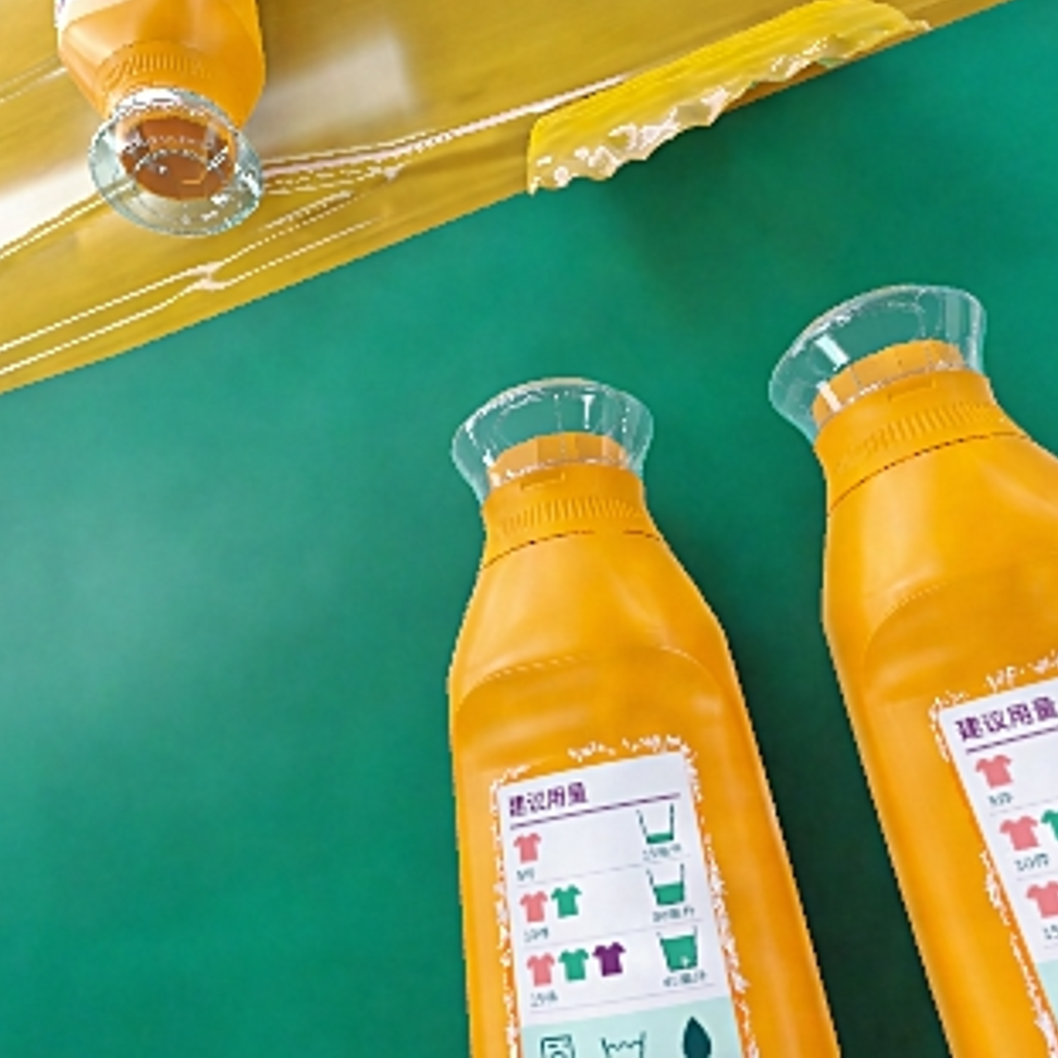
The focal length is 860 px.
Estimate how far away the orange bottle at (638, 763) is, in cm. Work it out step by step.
Actual size ≈ 7.7 cm
Opposite edges: (456, 776), (758, 756)
Size in pixels = √((758 - 456)² + (776 - 756)²) = 303 px
Distance = focal length × actual size / size in pixels = 860 × 7.7 / 303 = 21.9 cm
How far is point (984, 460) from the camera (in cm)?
20.7
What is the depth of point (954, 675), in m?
0.196
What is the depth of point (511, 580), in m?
0.226
